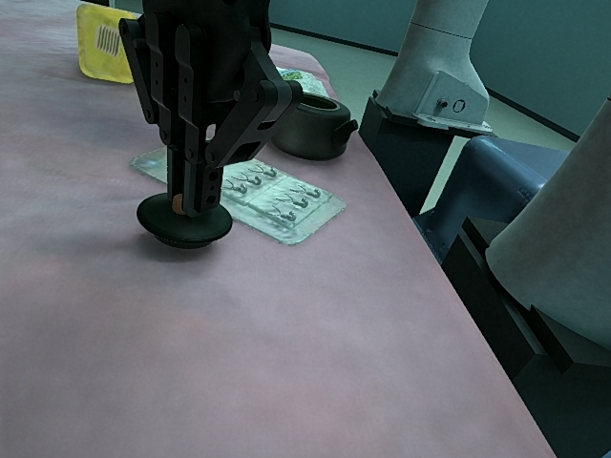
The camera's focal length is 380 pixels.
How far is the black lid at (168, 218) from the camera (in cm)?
23.2
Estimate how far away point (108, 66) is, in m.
0.492
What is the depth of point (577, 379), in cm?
26.8
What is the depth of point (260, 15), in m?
0.166
